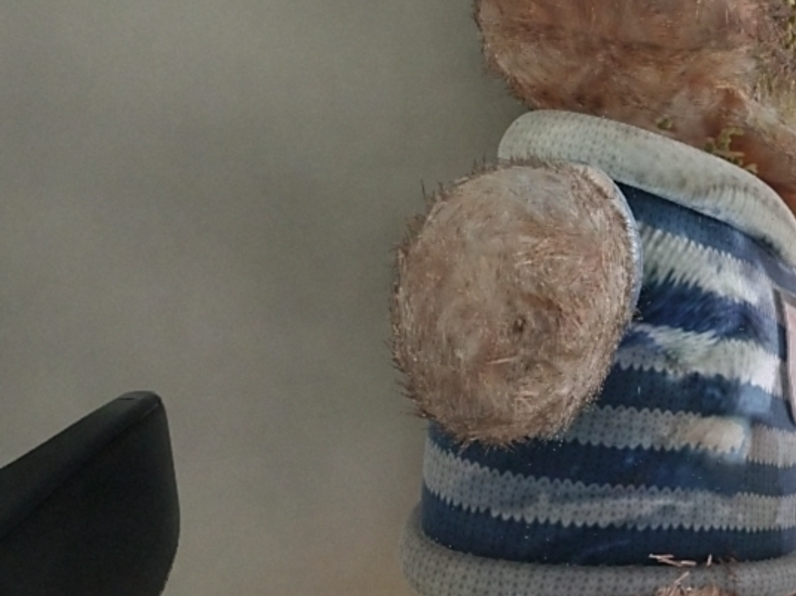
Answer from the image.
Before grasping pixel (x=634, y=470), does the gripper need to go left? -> no
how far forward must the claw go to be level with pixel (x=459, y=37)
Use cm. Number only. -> 17.8
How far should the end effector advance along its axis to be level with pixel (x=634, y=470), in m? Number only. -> 0.042
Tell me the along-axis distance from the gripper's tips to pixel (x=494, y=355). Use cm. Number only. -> 0.8
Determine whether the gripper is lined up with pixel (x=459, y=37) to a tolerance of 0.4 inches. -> no
